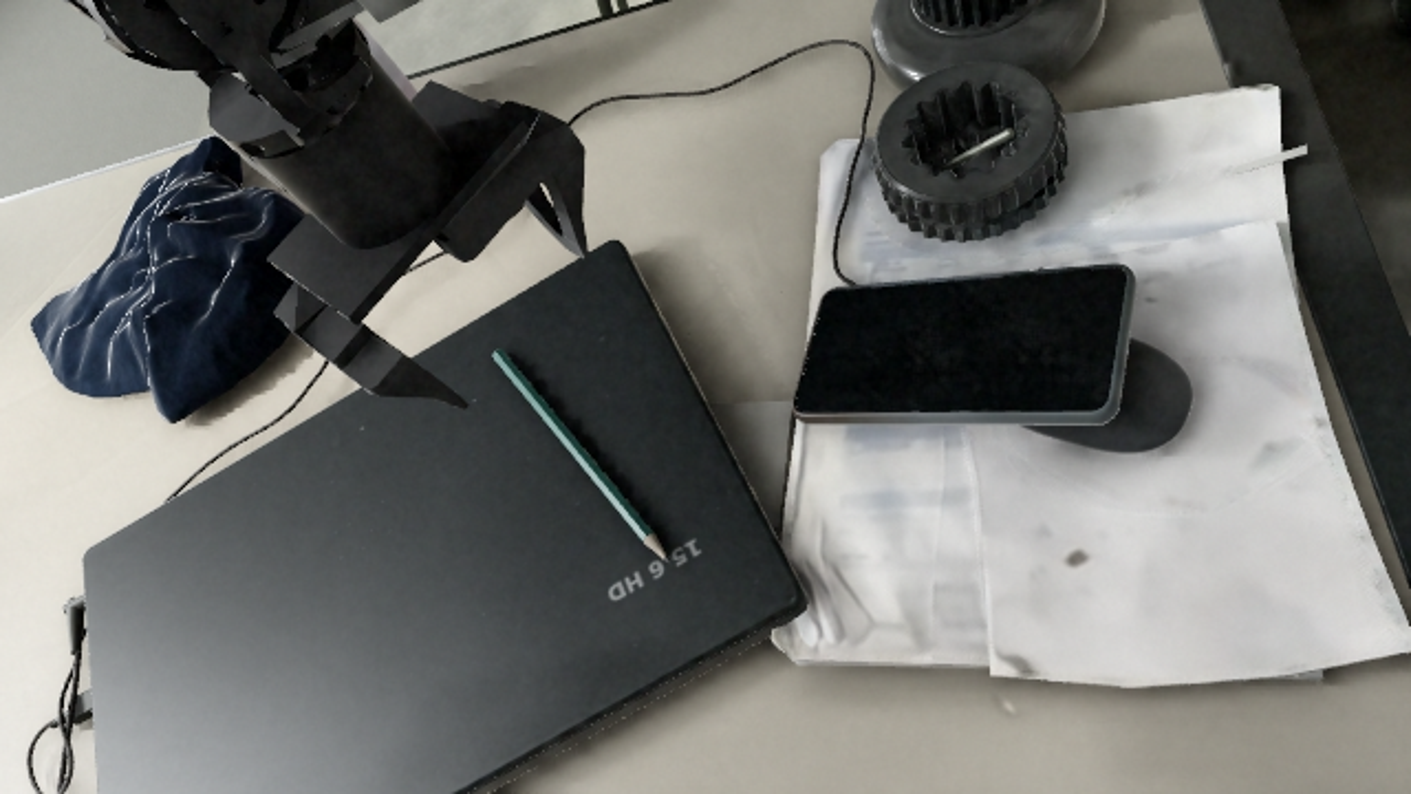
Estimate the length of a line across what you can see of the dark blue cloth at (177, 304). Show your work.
Physical span ≈ 19.1 cm
Opposite edges: (97, 398), (275, 191)
Apparent span = sqrt((275 - 97)^2 + (398 - 191)^2) = 273 px
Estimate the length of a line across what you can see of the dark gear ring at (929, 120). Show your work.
Physical span ≈ 9.7 cm
Opposite edges: (875, 171), (1066, 132)
Apparent span = sqrt((1066 - 875)^2 + (171 - 132)^2) = 195 px
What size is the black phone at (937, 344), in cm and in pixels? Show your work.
Physical span ≈ 16.0 cm
Opposite edges: (806, 344), (1128, 344)
Apparent span = 1128 - 806 = 322 px
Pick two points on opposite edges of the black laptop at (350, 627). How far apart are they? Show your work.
Physical span ≈ 37.9 cm
Opposite edges: (97, 769), (718, 422)
Apparent span = sqrt((718 - 97)^2 + (769 - 422)^2) = 711 px
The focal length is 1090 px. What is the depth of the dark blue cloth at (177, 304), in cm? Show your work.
Depth = focal length * physical span / apparent span = 1090 * 19.1 / 273 = 76.3 cm
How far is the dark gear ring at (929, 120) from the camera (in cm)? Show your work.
Depth = focal length * physical span / apparent span = 1090 * 9.7 / 195 = 54.2 cm
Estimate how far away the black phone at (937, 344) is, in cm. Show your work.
Depth = focal length * physical span / apparent span = 1090 * 16.0 / 322 = 54.2 cm
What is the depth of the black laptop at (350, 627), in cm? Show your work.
Depth = focal length * physical span / apparent span = 1090 * 37.9 / 711 = 58.1 cm
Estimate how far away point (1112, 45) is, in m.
0.612
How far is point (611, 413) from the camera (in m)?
0.580
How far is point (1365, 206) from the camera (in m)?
1.299
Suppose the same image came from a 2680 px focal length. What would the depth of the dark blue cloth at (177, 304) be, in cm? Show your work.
Depth = focal length * physical span / apparent span = 2680 * 19.1 / 273 = 187.5 cm
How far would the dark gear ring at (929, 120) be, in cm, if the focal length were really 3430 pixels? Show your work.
Depth = focal length * physical span / apparent span = 3430 * 9.7 / 195 = 170.6 cm
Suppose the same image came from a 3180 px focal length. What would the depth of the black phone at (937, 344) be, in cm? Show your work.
Depth = focal length * physical span / apparent span = 3180 * 16.0 / 322 = 158.0 cm
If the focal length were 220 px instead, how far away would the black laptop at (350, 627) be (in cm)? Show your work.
Depth = focal length * physical span / apparent span = 220 * 37.9 / 711 = 11.7 cm
